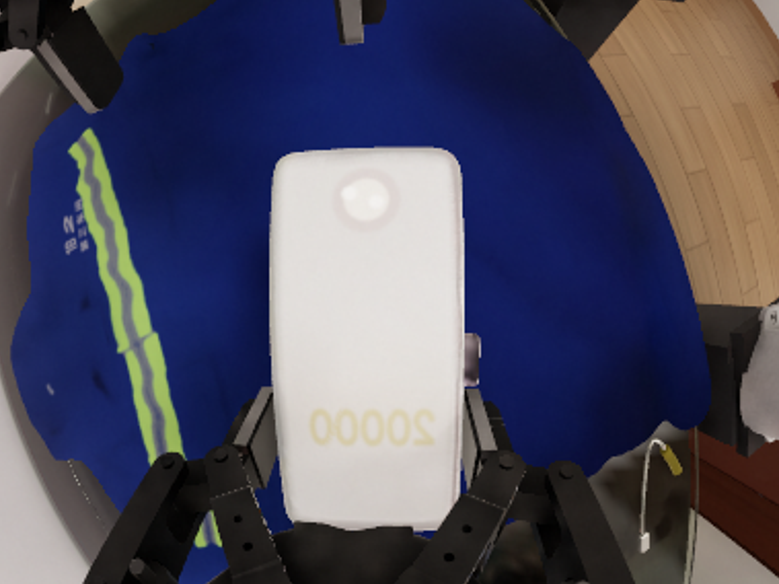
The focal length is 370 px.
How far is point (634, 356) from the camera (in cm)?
29.3
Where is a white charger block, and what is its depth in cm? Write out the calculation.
Location: (385, 237)
Opposite edges: (271, 339), (480, 339)
Size in the image = 480 - 271 = 209 px
True size ≈ 7.6 cm
Depth = focal length × true size / size in the image = 370 × 7.6 / 209 = 13.5 cm
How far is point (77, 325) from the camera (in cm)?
28.4
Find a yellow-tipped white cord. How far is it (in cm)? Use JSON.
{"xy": [666, 451], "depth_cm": 30.1}
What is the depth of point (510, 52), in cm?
26.7
